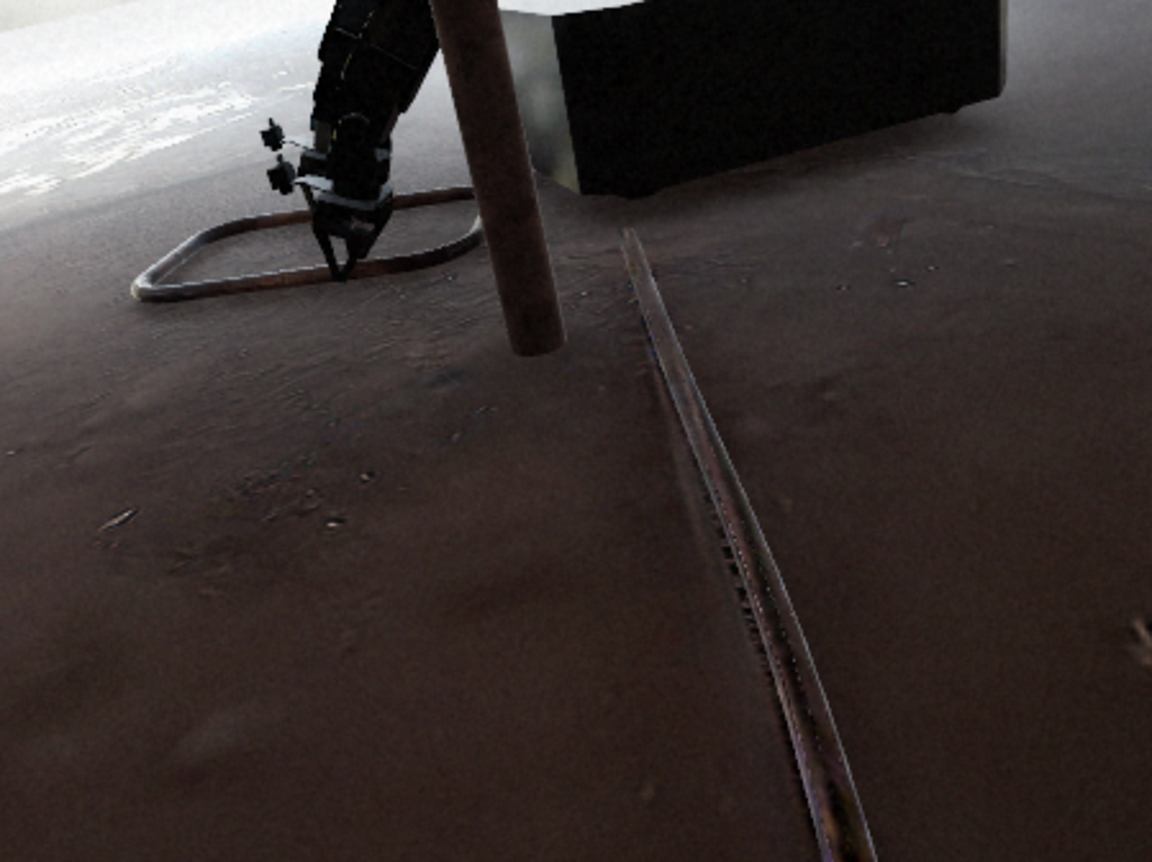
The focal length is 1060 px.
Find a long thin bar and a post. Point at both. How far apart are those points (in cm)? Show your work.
Long thin bar: pixel (819, 770), depth ≈ 46.1 cm
Post: pixel (511, 229), depth ≈ 92.7 cm
Offset in the image plane ≈ 34.1 cm
Depth offset = 92.7 − 46.1 = 46.6 cm
Distance = √(offset in the image plane² + depth offset²) = √(34.1² + 46.6²) = 57.7 cm
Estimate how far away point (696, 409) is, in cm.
78.3
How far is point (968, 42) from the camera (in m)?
1.289
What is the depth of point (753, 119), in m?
1.239
